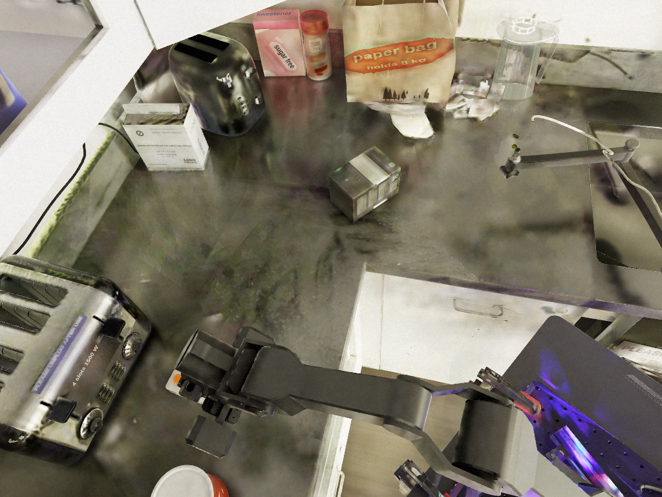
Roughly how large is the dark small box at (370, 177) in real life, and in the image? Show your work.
True size ≈ 16.1 cm
Edges: (333, 203), (394, 162)
Apparent size = √((394 - 333)² + (203 - 162)²) = 73 px
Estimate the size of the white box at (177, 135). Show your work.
True size ≈ 16.9 cm
Edges: (128, 135), (204, 135)
Apparent size = 204 - 128 = 76 px
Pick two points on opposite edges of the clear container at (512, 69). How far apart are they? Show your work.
True size ≈ 11.9 cm
Edges: (497, 59), (544, 70)
Apparent size = √((544 - 497)² + (70 - 59)²) = 48 px
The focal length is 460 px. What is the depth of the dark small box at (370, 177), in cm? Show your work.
Distance = focal length × true size / apparent size = 460 × 16.1 / 73 = 101.5 cm
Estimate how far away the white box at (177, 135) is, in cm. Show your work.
Distance = focal length × true size / apparent size = 460 × 16.9 / 76 = 102.3 cm
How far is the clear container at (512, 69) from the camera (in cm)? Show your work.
Distance = focal length × true size / apparent size = 460 × 11.9 / 48 = 114.0 cm
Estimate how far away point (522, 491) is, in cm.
42.3
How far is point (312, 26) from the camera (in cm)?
115.2
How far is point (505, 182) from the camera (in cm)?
104.4
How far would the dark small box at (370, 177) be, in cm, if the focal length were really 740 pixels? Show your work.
Distance = focal length × true size / apparent size = 740 × 16.1 / 73 = 163.2 cm
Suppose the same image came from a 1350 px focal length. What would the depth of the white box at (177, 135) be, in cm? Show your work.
Distance = focal length × true size / apparent size = 1350 × 16.9 / 76 = 300.2 cm
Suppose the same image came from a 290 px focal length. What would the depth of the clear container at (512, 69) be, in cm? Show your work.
Distance = focal length × true size / apparent size = 290 × 11.9 / 48 = 71.9 cm
